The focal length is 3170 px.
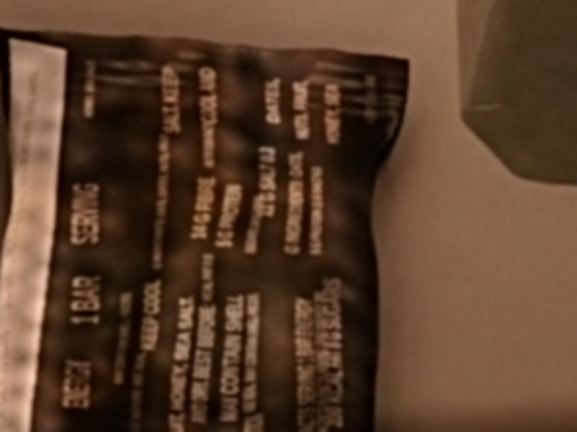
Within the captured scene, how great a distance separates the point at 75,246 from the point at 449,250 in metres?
0.060

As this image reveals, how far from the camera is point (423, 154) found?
500mm

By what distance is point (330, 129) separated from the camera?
0.486m

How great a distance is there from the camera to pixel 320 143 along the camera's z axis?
0.484 m

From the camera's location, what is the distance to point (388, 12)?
516 mm

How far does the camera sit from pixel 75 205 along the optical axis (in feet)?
1.555

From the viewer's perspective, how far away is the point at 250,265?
1.539ft

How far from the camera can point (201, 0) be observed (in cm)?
51.6

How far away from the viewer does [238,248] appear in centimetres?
47.1

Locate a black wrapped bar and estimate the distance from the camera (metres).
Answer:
(256, 429), 0.452 metres

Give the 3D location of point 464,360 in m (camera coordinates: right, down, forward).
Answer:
(0.027, 0.022, 0.477)

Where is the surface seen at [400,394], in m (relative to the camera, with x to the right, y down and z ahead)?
(0.017, 0.027, 0.473)

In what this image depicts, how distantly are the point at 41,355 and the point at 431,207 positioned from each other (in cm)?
7.1

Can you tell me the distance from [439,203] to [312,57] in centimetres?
3.0
